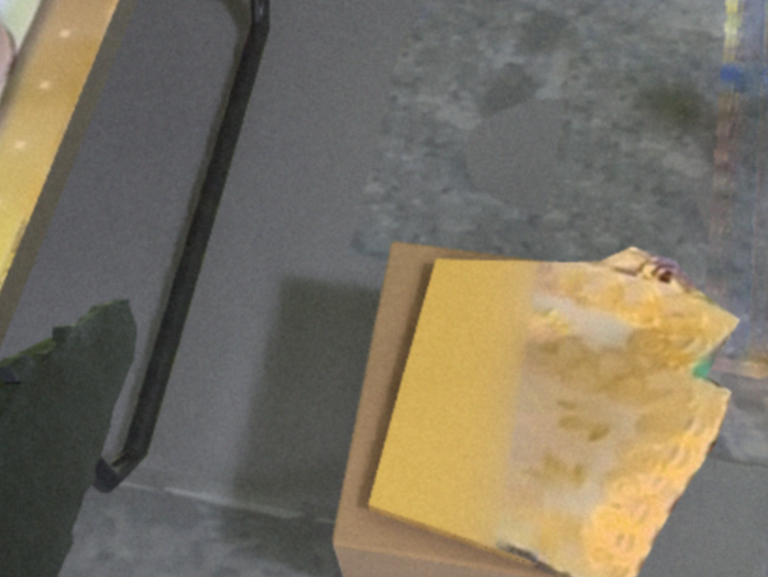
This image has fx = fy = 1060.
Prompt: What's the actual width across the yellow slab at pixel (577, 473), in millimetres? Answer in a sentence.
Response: The width of the yellow slab at pixel (577, 473) is 123 mm.

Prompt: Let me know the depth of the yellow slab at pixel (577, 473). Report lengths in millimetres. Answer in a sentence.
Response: Looking through the camera, the yellow slab at pixel (577, 473) is about 401 mm away.

